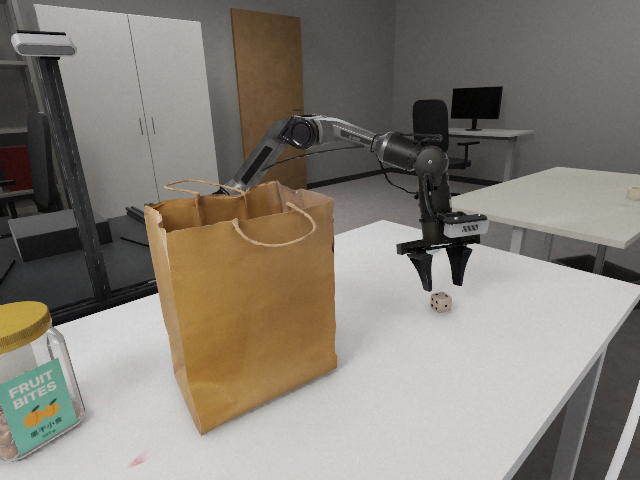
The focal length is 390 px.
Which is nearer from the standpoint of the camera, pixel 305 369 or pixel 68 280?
pixel 305 369

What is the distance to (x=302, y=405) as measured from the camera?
0.521 m

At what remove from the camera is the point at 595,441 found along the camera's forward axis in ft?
4.415

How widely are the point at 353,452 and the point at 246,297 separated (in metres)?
0.217

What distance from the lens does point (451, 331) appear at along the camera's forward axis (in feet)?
2.217

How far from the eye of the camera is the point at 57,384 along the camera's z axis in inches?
18.31

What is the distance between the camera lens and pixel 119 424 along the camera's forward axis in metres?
0.499

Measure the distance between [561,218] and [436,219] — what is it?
1022 mm

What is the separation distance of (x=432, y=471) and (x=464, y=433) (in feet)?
0.237

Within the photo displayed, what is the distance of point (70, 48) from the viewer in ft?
2.210

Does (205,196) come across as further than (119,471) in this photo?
Yes

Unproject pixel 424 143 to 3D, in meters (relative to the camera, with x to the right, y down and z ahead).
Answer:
(0.190, -0.175, 0.709)

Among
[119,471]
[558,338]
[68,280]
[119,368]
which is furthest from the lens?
[68,280]

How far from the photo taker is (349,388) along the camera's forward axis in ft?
1.803

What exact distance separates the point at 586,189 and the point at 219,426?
6.631ft

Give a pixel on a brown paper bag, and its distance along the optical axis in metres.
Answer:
(254, 304), 0.463 metres

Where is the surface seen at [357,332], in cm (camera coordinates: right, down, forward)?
(6.5, 16.1, 68.1)

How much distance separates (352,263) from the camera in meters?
0.968
